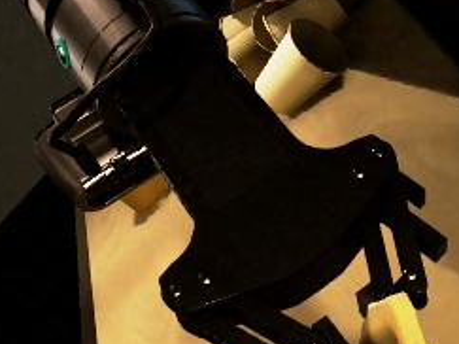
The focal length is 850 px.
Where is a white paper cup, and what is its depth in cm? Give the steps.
Location: (280, 89)
Edge pixels: (280, 43), (317, 91)
Apparent size = sqrt((317 - 280)**2 + (91 - 43)**2) = 61 px
True size ~ 6.2 cm
Depth = focal length * true size / apparent size = 850 * 6.2 / 61 = 86.4 cm
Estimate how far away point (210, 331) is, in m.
0.259
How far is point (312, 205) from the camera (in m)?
0.272
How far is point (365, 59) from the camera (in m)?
0.860
